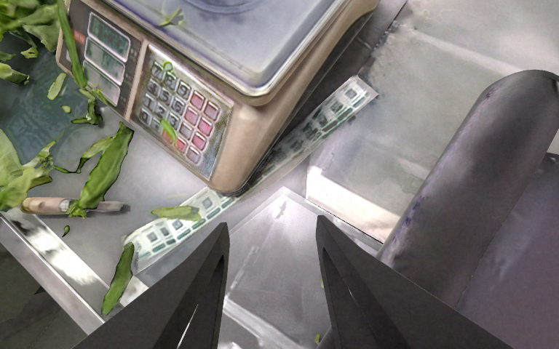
So if I just push forward from here, do I pass within 30mm of the label strip @ x=268, y=171? No.
How far forward of the tool tip is the loose leaf @ x=84, y=119, along the tool axis? 241mm ahead.
What's the along-axis gap between the gripper tips and the label strip @ x=268, y=171? Around 164mm forward.
how far sideways is the loose leaf @ x=84, y=119 from the tool tip 256mm to the left or so.
Is the green leaf @ x=61, y=9 beyond where the jaws end up after a 500mm advance along their pointing direction? No.
Which way should I jog the tool to line it up with the green leaf @ x=61, y=9, left or right? Confirmed: left.
sideways offset the pale cylinder @ x=48, y=207 vs gripper 281mm to the left, roughly.
The point at x=309, y=208 and the point at x=554, y=324, which one is more close to the robot fingers? The point at x=309, y=208 is closer.
